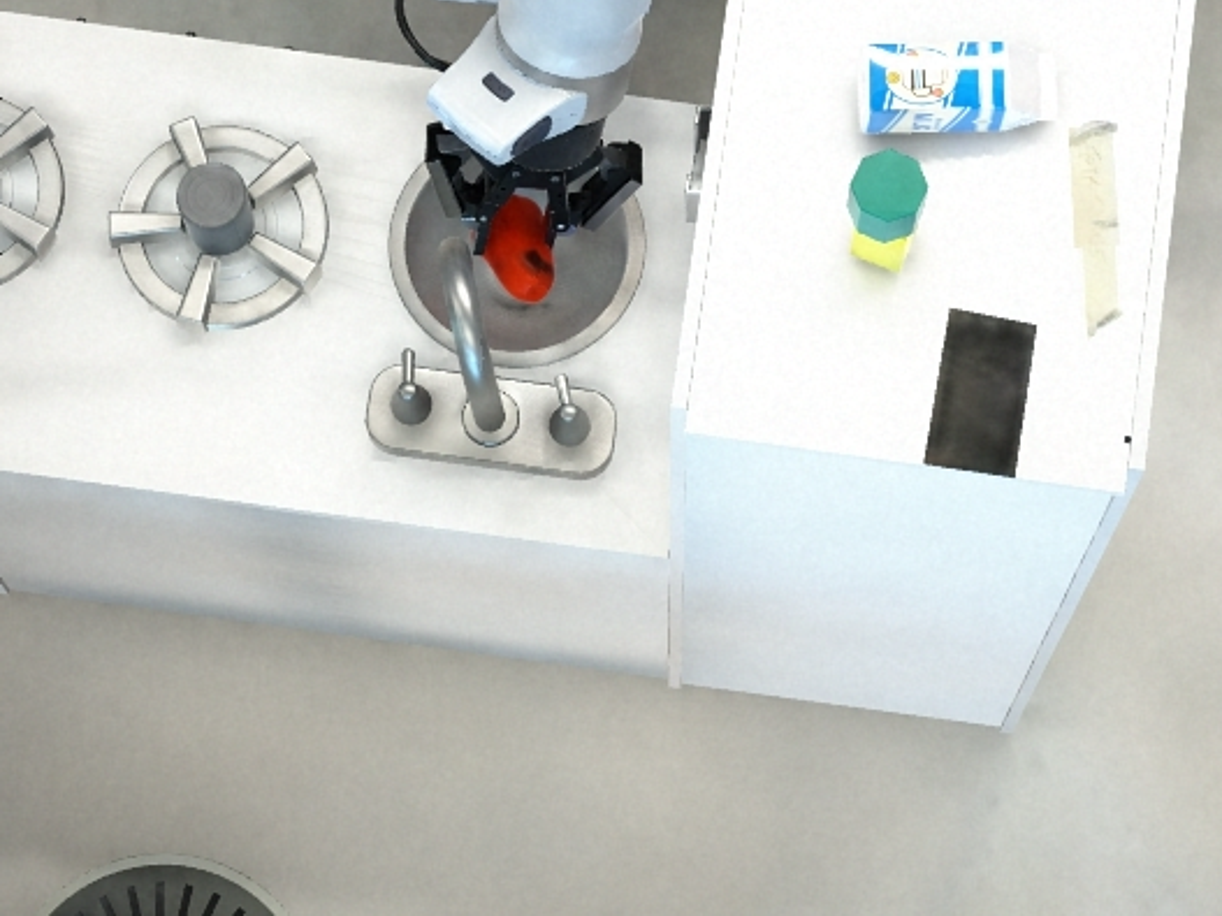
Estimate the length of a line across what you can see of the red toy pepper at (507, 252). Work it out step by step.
True span ≈ 4.2 cm
Edges: (482, 259), (545, 243)
Span in pixels = sqrt((545 - 482)^2 + (259 - 243)^2) = 65 px
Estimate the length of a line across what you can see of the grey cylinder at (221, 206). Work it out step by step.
True span ≈ 4.2 cm
Edges: (183, 219), (247, 198)
Span in pixels = sqrt((247 - 183)^2 + (219 - 198)^2) = 67 px
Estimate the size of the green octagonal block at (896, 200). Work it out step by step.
True span ≈ 4.1 cm
Edges: (851, 181), (922, 211)
Span in pixels = sqrt((922 - 851)^2 + (211 - 181)^2) = 77 px
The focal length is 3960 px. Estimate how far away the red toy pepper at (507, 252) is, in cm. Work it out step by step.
Distance from the camera = focal length * true span / span in pixels = 3960 * 4.2 / 65 = 255.9 cm
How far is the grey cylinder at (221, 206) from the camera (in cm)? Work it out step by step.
Distance from the camera = focal length * true span / span in pixels = 3960 * 4.2 / 67 = 248.2 cm
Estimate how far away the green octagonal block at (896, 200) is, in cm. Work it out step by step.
Distance from the camera = focal length * true span / span in pixels = 3960 * 4.1 / 77 = 210.9 cm
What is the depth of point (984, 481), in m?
2.198
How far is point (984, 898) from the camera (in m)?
2.876
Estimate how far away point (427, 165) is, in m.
2.453
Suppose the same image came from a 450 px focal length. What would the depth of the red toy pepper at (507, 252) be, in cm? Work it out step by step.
Distance from the camera = focal length * true span / span in pixels = 450 * 4.2 / 65 = 29.1 cm
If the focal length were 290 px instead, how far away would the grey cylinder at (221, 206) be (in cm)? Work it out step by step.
Distance from the camera = focal length * true span / span in pixels = 290 * 4.2 / 67 = 18.2 cm
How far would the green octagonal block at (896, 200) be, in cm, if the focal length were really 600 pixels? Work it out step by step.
Distance from the camera = focal length * true span / span in pixels = 600 * 4.1 / 77 = 31.9 cm
